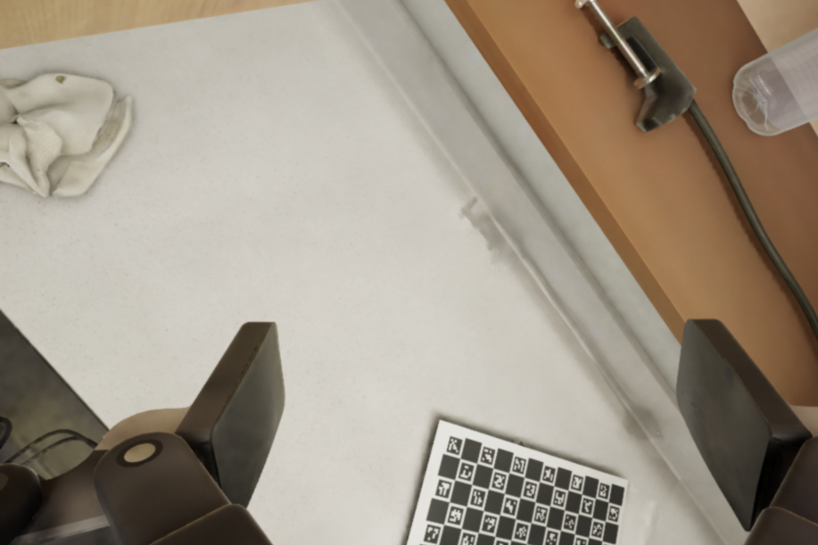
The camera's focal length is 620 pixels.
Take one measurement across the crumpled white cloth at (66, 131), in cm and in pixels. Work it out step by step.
Physical size ≈ 15.0 cm
Edges: (66, 74), (66, 196)
Size in the image = 196 − 74 = 122 px
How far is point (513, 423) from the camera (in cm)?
98.1
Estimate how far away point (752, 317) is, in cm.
51.5
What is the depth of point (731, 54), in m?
0.592
